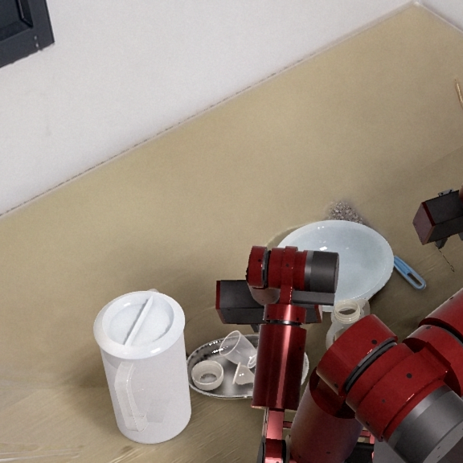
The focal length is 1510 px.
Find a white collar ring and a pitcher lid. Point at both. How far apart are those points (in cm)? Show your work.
White collar ring: pixel (198, 371), depth ≈ 242.2 cm
Pitcher lid: pixel (127, 320), depth ≈ 223.9 cm
Difference in the image plane ≈ 13.1 cm
Depth difference = 242.2 − 223.9 = 18.3 cm
Straight-line distance = √(difference in the image plane² + depth difference²) = √(13.1² + 18.3²) = 22.5 cm
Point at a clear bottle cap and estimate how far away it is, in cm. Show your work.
Pixel: (230, 346)
Edges: (225, 338), (253, 366)
Size in the image = √((253 − 225)² + (366 − 338)²) = 40 px
True size ≈ 6.5 cm
Distance = focal length × true size / size in the image = 1510 × 6.5 / 40 = 245.4 cm
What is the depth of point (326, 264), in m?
2.021
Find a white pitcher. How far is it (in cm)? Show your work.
Pixel: (142, 418)
Edges: (111, 398), (188, 383)
Size in the image = √((188 − 111)² + (398 − 383)²) = 78 px
True size ≈ 11.9 cm
Distance = focal length × true size / size in the image = 1510 × 11.9 / 78 = 230.4 cm
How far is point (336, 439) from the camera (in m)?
1.855
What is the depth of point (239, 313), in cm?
220.0
